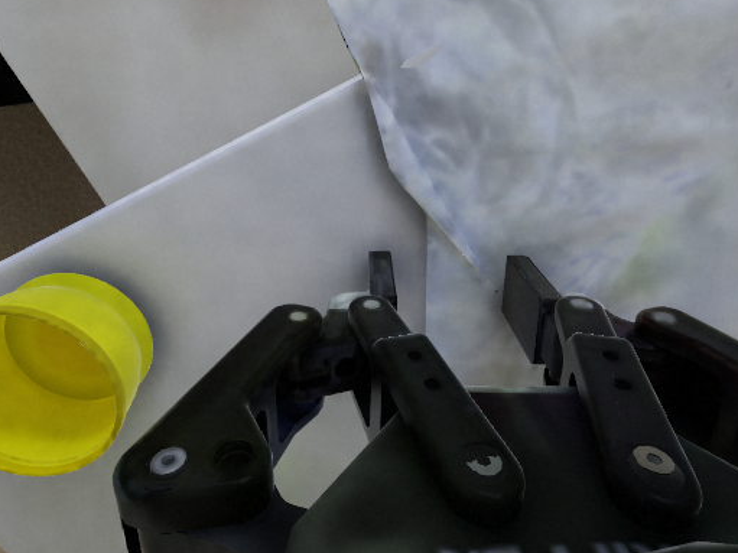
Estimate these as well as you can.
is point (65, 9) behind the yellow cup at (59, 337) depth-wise Yes.
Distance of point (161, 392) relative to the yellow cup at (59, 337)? 0.041 metres.
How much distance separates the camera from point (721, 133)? 0.151 metres.
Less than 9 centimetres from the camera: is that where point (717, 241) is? No.
